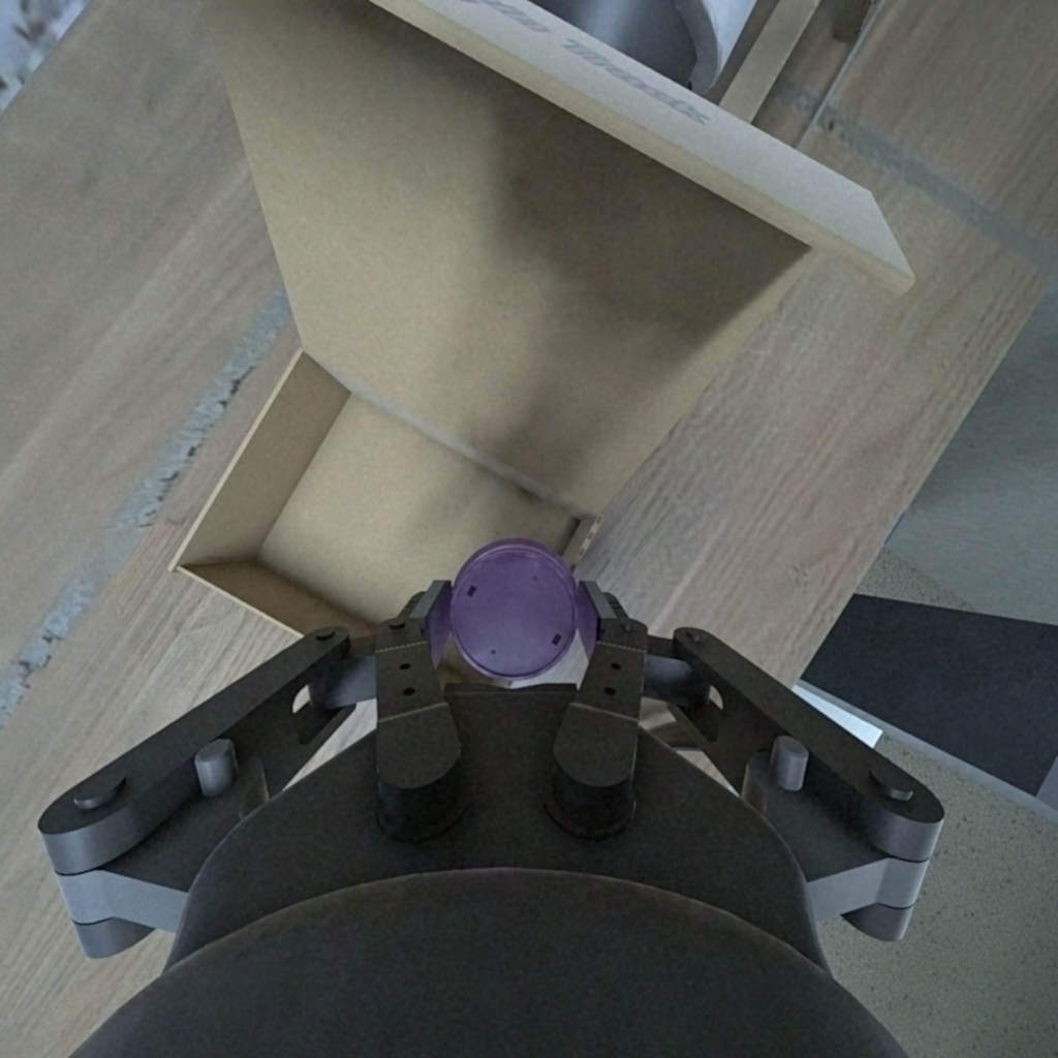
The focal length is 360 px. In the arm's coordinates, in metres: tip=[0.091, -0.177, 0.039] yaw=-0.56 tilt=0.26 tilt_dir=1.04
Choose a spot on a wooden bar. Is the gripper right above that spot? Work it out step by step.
Wooden bar: at (768, 45)
Spot straight below the gripper: (518, 577)
Offset right in the picture ≈ 0.178 m
Offset up in the picture ≈ 0.386 m
Picture right, in the arm's axes = (cos(yaw), sin(yaw)) = (cos(-0.56), sin(-0.56)) = (0.847, -0.531)
Picture up, in the arm's axes = (-sin(yaw), cos(yaw)) = (0.531, 0.847)
Move = offset right × picture right + offset up × picture up = 0.178 × (0.847, -0.531) + 0.386 × (0.531, 0.847) = (0.356, 0.232) m
Goal = tip + move = (0.091, -0.177) + (0.356, 0.232) = (0.447, 0.055) m
Length of the move = √(0.356² + 0.232²) = 0.425 m
Lined up (within 0.02 m)? 0.425 ≥ 0.02, so no
